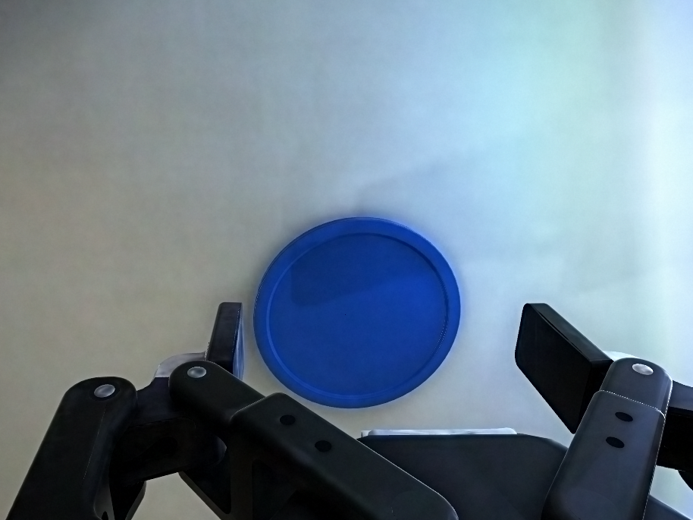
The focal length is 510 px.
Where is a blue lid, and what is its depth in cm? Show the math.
Location: (398, 309)
Endpoints: (253, 312), (460, 312)
Span in pixels = 460 - 253 = 207 px
True span ≈ 7.5 cm
Depth = focal length · true span / span in pixels = 510 · 7.5 / 207 = 18.5 cm
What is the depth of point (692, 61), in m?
0.163
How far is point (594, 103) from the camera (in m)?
0.166
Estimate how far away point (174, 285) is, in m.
0.179
